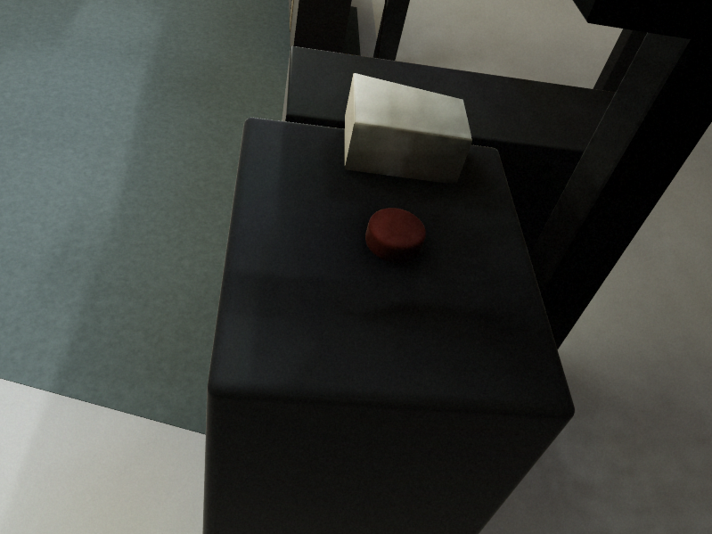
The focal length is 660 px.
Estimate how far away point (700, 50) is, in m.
0.415
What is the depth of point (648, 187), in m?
0.496
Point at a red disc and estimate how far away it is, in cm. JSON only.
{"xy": [405, 229], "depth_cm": 53.6}
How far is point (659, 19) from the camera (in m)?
0.372
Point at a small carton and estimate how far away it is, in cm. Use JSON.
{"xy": [411, 145], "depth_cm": 58.5}
